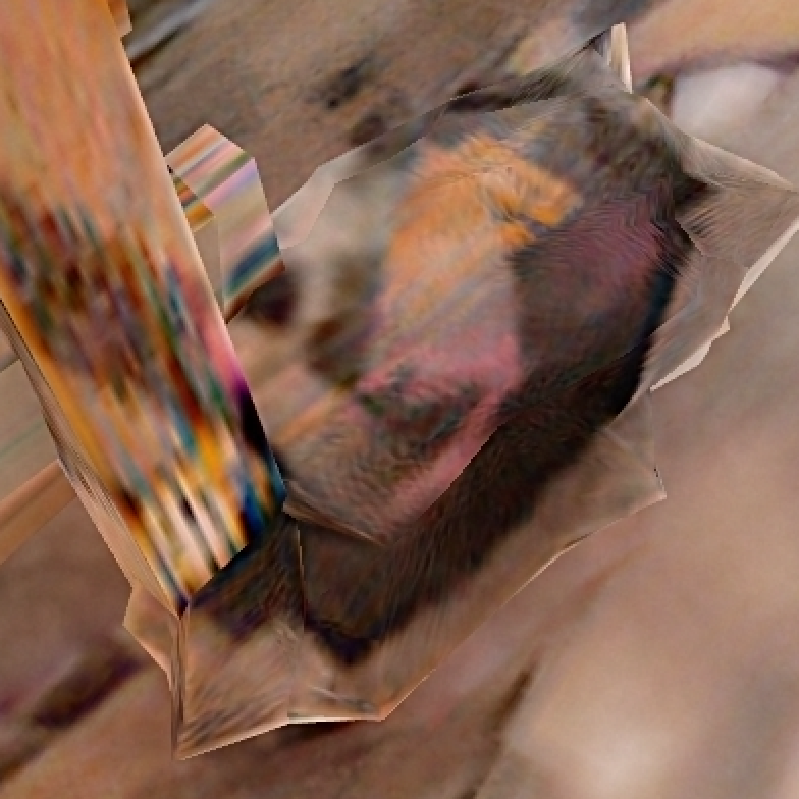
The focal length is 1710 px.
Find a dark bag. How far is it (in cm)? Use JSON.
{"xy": [435, 459], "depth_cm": 67.7}
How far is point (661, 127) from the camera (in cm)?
76.5
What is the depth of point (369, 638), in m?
0.643
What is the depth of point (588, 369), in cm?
70.0
